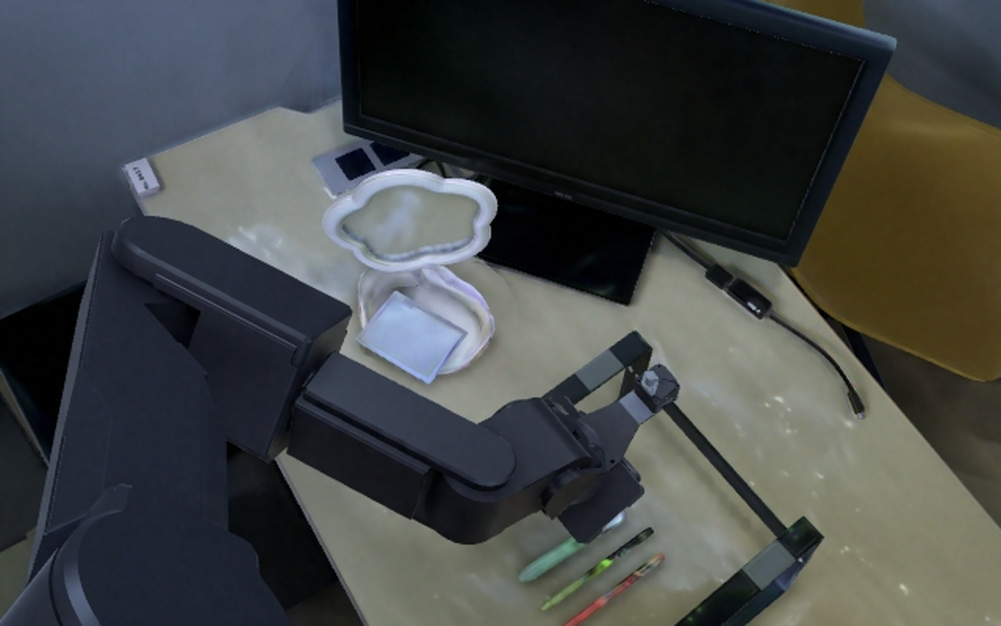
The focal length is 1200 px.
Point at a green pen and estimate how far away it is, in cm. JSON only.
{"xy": [573, 589], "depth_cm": 114.4}
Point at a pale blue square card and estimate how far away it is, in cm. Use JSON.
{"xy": [427, 332], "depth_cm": 128.5}
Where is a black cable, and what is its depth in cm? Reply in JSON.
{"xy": [718, 273], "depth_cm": 134.3}
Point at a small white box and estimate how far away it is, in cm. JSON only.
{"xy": [143, 171], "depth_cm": 138.6}
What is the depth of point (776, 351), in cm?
130.6
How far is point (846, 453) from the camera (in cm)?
124.4
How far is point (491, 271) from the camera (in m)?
1.344
